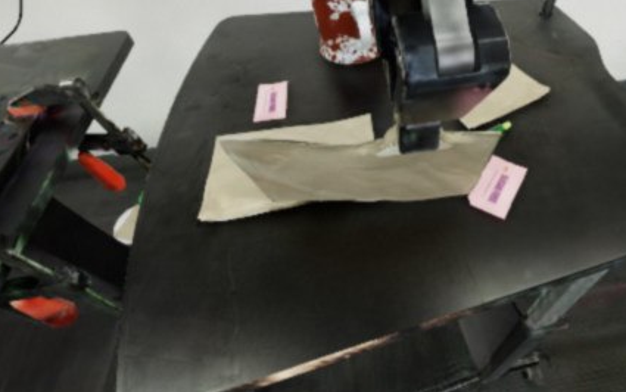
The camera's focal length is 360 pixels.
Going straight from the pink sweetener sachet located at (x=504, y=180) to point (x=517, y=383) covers 102.0 cm.
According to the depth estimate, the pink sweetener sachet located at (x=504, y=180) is 29.2 cm from the camera.
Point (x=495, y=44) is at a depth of 7.8 cm.
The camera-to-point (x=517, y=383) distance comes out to 101.2 cm.
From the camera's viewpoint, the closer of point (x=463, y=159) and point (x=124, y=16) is point (x=463, y=159).
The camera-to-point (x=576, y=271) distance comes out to 24.0 cm.
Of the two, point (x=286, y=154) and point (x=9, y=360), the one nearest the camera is point (x=286, y=154).
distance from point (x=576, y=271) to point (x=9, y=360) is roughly 176.3 cm
